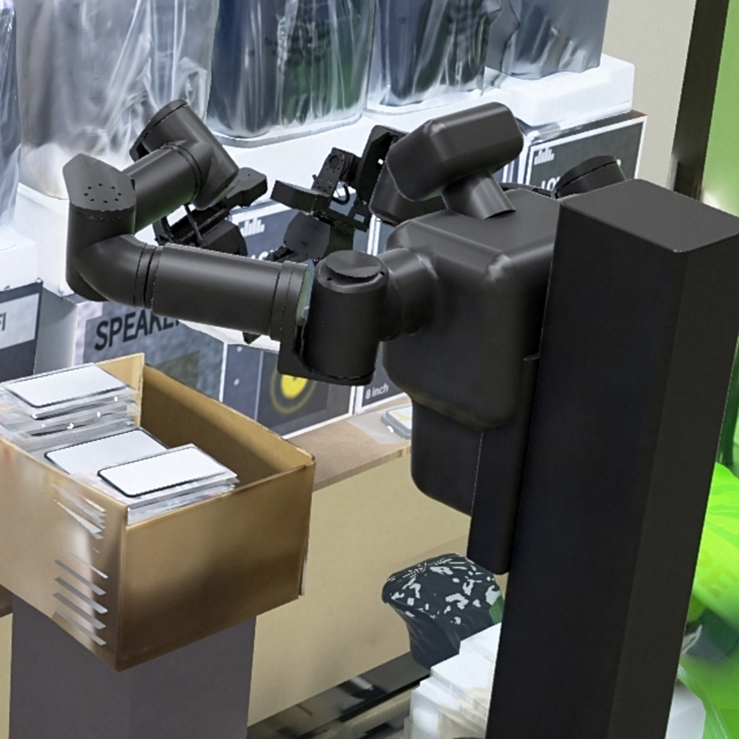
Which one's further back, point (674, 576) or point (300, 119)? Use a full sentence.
Between point (674, 576) and point (300, 119), the greater distance from the camera belongs to point (300, 119).
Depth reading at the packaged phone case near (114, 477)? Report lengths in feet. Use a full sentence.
Seen from the camera, the packaged phone case near (114, 477) lies at a depth of 9.2 feet.
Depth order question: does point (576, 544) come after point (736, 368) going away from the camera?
no
